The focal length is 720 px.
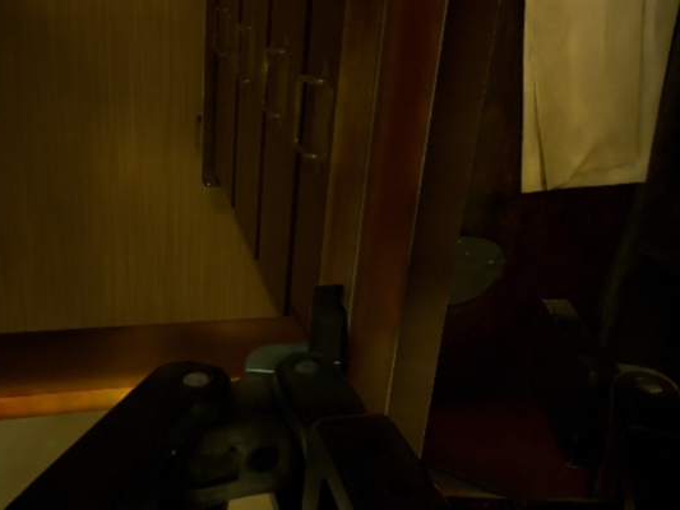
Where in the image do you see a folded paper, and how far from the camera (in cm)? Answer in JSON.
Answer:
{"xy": [583, 129], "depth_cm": 50.8}

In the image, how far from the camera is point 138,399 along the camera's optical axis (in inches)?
4.41

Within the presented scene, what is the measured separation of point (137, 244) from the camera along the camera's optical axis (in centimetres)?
129.8

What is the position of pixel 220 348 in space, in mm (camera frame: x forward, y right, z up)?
(595, -98, -77)

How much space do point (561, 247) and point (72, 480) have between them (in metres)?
0.51

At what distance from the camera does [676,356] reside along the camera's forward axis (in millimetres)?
632

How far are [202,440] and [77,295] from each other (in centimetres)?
127.1

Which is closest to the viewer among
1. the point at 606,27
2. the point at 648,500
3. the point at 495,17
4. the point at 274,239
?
the point at 648,500

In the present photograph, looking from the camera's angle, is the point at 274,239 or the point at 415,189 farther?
the point at 274,239

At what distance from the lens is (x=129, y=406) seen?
110 mm

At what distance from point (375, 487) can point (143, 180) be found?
122.5 cm

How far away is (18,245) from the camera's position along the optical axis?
1.24 m

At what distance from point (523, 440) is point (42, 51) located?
3.110ft

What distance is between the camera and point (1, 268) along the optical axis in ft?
4.09

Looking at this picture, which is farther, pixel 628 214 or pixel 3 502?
pixel 3 502

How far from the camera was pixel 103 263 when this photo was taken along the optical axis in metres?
1.29

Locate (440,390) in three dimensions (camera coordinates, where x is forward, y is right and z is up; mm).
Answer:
(577, 81, -109)

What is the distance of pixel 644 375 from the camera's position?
13.1cm
